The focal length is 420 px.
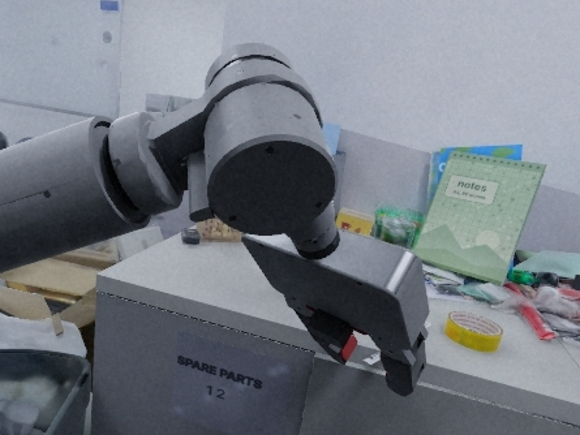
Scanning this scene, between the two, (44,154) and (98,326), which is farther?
(98,326)

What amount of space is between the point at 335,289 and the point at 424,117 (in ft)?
2.99

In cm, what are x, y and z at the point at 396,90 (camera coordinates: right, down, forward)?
(29.0, -34.8, 117.7)

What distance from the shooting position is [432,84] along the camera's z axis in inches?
45.48

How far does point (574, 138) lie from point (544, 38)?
261 millimetres

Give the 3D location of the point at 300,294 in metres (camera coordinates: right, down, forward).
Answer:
(0.011, 0.086, 0.464)

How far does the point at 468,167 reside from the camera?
105.6 centimetres

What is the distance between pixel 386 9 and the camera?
1146mm

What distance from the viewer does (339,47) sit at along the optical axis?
1.19 m

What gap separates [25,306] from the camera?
1.20 m

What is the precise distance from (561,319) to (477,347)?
25.0 centimetres

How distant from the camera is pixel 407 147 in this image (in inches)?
45.68

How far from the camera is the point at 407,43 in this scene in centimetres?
115.0

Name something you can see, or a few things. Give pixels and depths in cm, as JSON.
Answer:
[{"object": "blue rectangular slab", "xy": [434, 175], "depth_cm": 111.8}, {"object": "whitish packet", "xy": [551, 298], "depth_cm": 85.8}, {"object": "green rectangular notepad", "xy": [464, 214], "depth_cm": 102.3}]

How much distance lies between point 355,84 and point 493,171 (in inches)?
17.11

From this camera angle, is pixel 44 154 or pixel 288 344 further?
pixel 288 344

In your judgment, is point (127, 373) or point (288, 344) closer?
point (288, 344)

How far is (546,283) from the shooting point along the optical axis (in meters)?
0.96
